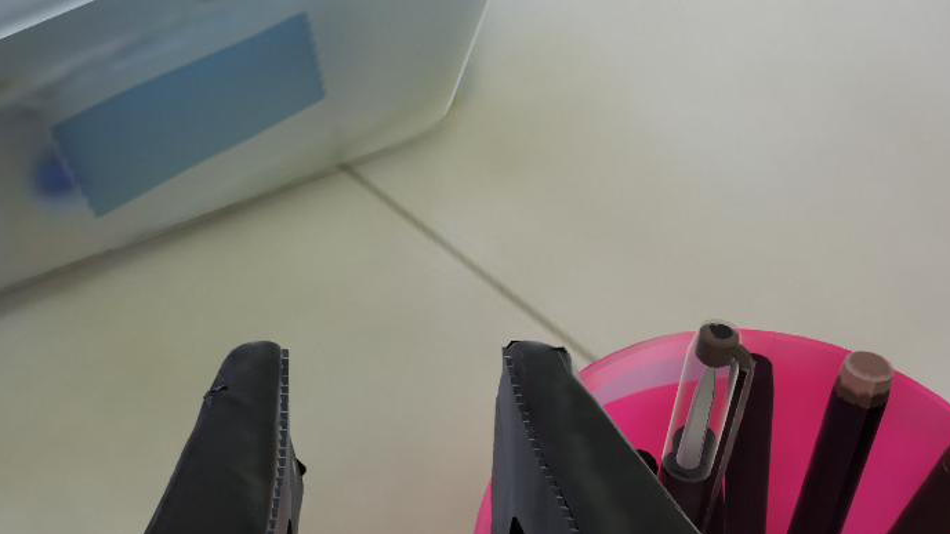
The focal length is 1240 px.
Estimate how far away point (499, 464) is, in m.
0.104
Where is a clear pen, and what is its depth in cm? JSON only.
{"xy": [702, 392], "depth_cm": 24.7}
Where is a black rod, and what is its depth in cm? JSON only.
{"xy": [847, 435], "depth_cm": 24.8}
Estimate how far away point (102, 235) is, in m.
0.403
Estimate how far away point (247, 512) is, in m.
0.079
